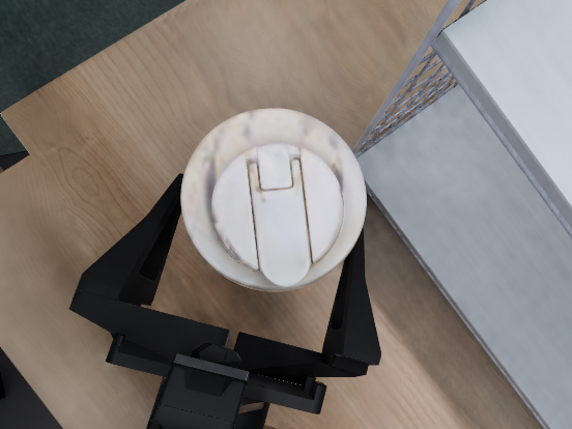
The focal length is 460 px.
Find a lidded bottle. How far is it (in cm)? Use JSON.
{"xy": [291, 199], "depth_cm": 19.1}
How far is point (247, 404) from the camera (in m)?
0.189
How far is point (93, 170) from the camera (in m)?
0.354
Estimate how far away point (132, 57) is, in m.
0.365
